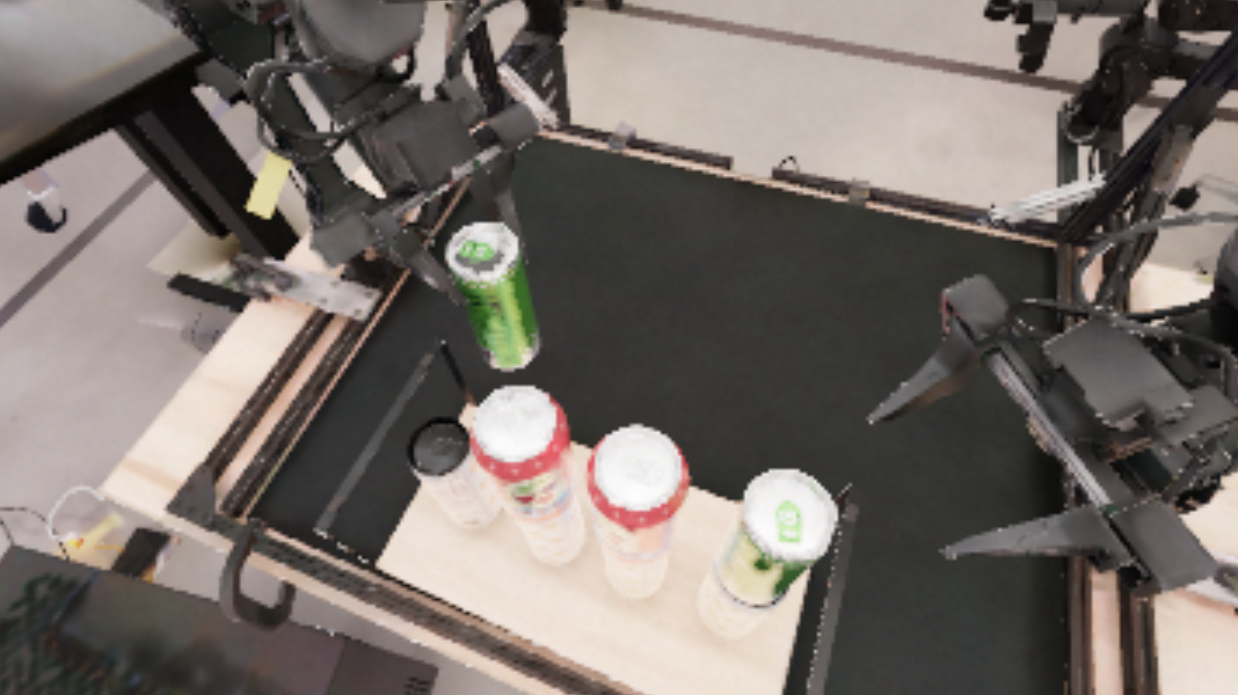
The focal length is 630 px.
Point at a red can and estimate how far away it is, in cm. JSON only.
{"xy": [627, 488], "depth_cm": 38.5}
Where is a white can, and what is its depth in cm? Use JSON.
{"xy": [728, 602], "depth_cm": 47.0}
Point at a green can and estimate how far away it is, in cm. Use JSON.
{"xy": [495, 304], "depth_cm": 46.6}
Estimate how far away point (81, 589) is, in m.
0.960
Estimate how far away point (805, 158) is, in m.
2.168
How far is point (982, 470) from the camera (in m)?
0.698
